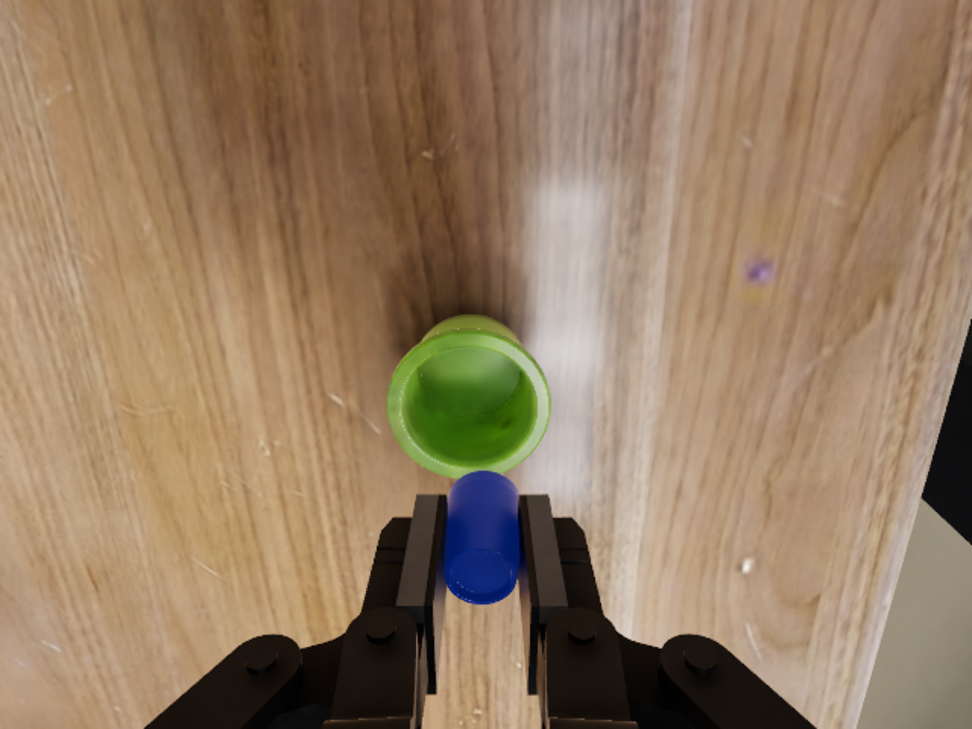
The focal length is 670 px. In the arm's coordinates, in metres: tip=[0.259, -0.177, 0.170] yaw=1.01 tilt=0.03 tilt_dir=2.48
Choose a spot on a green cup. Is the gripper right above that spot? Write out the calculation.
Green cup: pixel (451, 426)
Where the gripper would land: (483, 374)
Gap right in the image ≈ -0.011 m
Gap up in the image ≈ -0.016 m
Image right, in the arm's axes = (cos(yaw), sin(yaw)) = (cos(1.01), sin(1.01)) = (0.532, 0.847)
Image up, in the arm's axes = (-sin(yaw), cos(yaw)) = (-0.847, 0.532)
Move = gap right × image right + gap up × image up = -0.011 × (0.532, 0.847) + (-0.016) × (-0.847, 0.532) = (0.008, -0.018) m
Goal = tip + move = (0.259, -0.177) + (0.008, -0.018) = (0.267, -0.195) m
Distance to move = √(0.008² + (-0.018)²) = 0.01970 m
Lined up (within 0.02 m)? 0.01970 < 0.02, so yes
